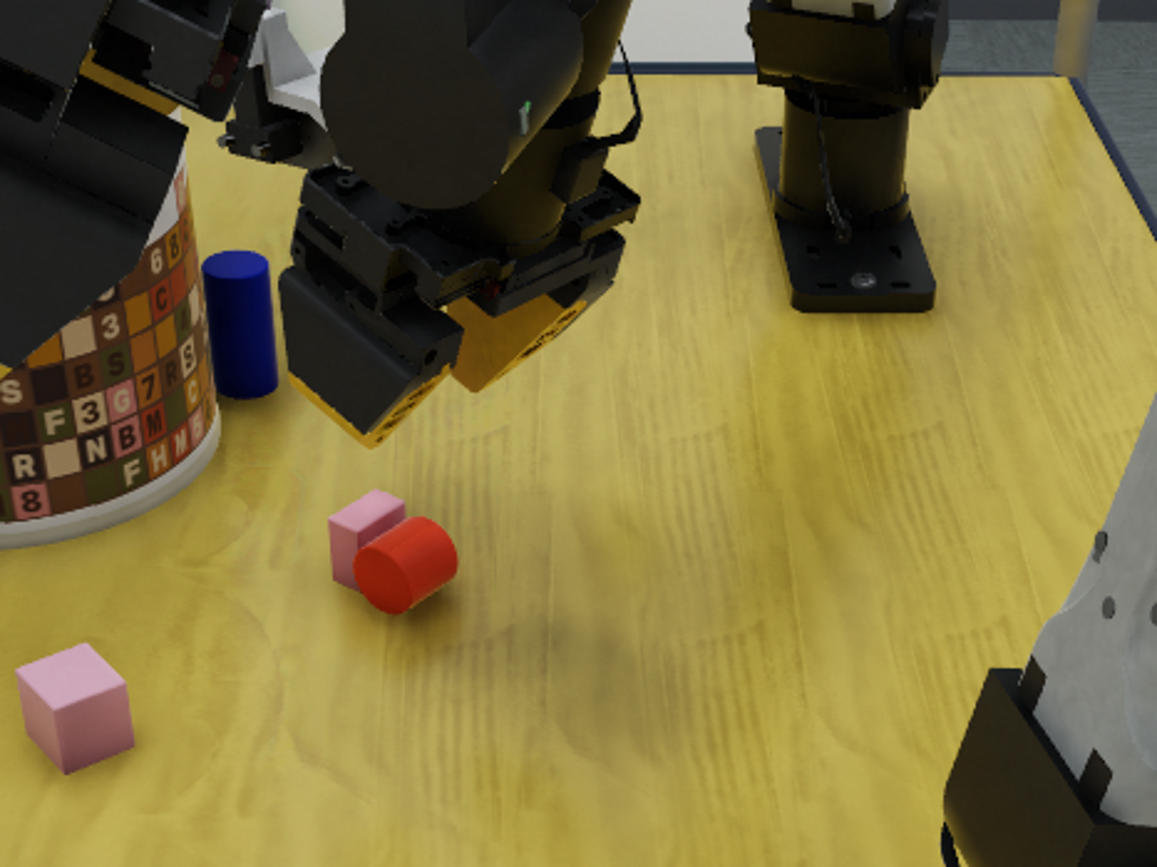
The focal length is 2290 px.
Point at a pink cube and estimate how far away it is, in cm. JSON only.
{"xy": [90, 694], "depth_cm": 77.3}
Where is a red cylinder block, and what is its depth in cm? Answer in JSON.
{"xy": [393, 575], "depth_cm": 85.4}
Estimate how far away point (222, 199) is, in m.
1.154
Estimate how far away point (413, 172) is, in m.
0.640
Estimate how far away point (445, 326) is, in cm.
74.2
